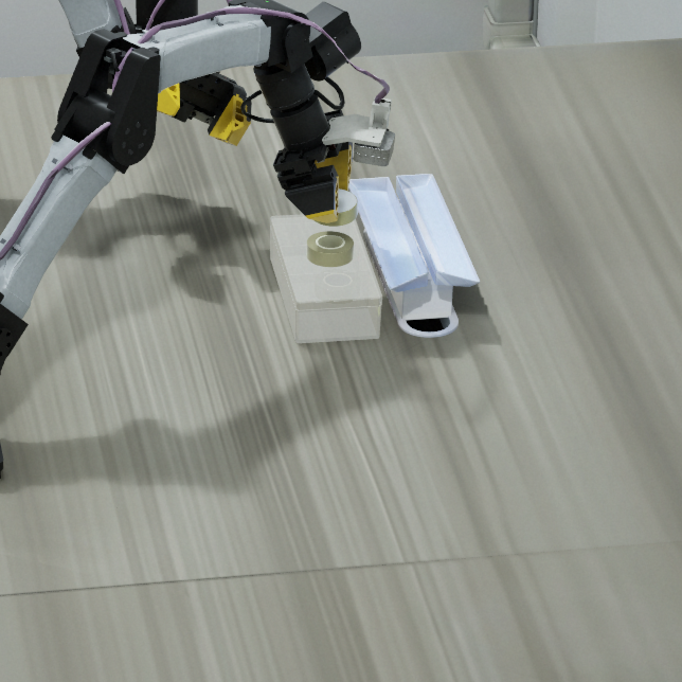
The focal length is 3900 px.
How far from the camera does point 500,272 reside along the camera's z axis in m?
4.618

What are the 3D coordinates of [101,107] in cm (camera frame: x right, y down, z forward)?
(-25.9, -25.2, 421.2)

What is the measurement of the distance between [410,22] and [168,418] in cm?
225.3

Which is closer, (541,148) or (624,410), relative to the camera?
(624,410)

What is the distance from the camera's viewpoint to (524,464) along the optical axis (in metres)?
4.242

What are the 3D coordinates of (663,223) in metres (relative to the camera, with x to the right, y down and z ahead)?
(0.392, -0.142, 4.735)

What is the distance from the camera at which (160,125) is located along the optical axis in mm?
4933

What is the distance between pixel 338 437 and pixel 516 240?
0.513m

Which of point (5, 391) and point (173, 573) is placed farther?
point (5, 391)

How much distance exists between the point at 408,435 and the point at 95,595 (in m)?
0.463

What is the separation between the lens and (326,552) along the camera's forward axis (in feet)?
13.384

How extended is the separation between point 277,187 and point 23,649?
104.1cm

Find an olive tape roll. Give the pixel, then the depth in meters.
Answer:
(340, 250), 4.500 meters

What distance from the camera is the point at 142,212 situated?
472.8 cm

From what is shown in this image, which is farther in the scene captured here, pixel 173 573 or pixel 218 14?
pixel 218 14

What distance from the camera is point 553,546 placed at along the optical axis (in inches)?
161.38

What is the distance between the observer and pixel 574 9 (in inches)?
246.26

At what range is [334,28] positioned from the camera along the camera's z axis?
4423mm
